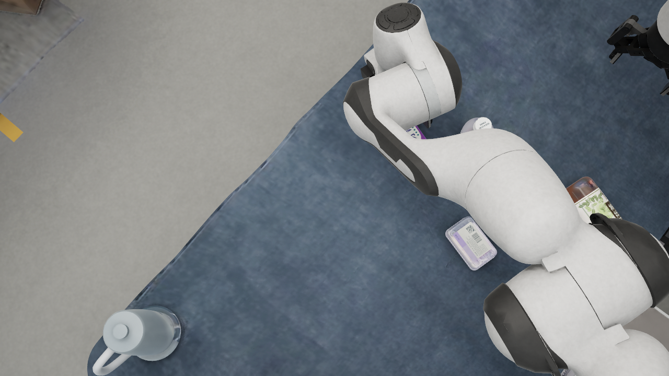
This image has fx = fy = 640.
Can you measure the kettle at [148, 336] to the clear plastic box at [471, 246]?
Approximately 62 cm

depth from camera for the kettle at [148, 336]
Approximately 108 cm

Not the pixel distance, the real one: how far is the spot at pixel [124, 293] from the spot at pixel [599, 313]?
Approximately 162 cm

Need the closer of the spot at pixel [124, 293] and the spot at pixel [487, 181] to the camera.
The spot at pixel [487, 181]

